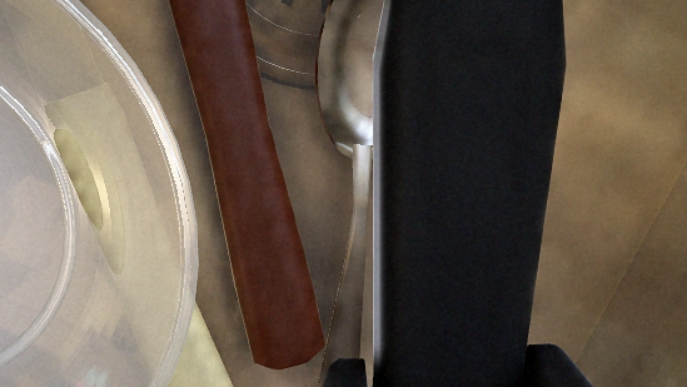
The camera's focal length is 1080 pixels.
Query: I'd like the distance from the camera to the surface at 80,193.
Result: around 227 mm
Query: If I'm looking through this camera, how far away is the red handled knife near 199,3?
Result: around 221 mm
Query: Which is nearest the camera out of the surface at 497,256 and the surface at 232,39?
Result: the surface at 497,256
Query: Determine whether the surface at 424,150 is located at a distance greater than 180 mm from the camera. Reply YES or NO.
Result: NO
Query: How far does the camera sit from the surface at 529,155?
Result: around 92 mm
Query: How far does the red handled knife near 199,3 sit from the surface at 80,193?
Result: around 47 mm
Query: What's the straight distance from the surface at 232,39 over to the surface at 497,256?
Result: around 139 mm
